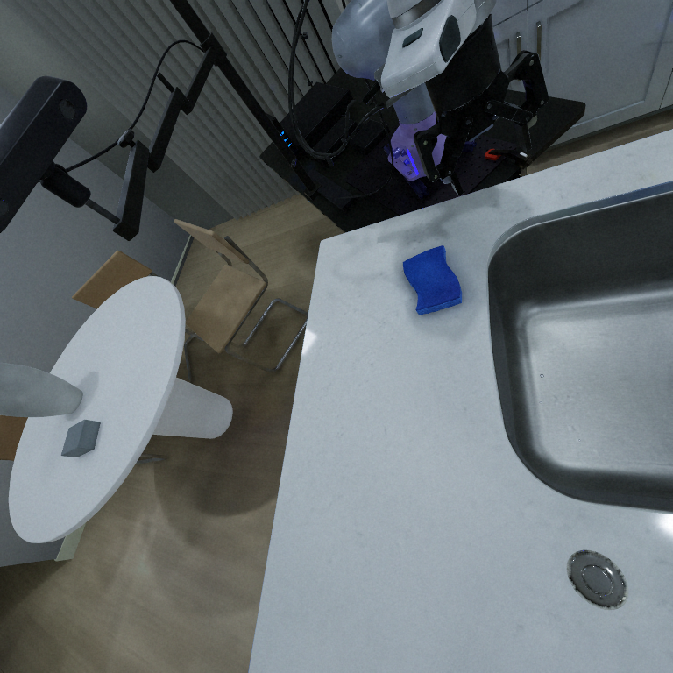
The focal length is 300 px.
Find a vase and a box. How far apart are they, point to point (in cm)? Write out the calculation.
Vase: pixel (26, 397), depth ≈ 120.2 cm
Box: pixel (78, 433), depth ≈ 115.7 cm
Offset across the image ≈ 27.4 cm
Depth offset = 120.2 - 115.7 = 4.5 cm
Straight-line distance = √(offset across the image² + depth offset²) = √(27.4² + 4.5²) = 27.8 cm
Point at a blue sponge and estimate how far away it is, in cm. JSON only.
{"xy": [433, 285], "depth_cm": 50.0}
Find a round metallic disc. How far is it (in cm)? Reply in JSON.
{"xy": [599, 585], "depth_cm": 29.5}
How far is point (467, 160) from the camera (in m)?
0.833
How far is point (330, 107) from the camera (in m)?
1.240
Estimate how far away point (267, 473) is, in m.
1.644
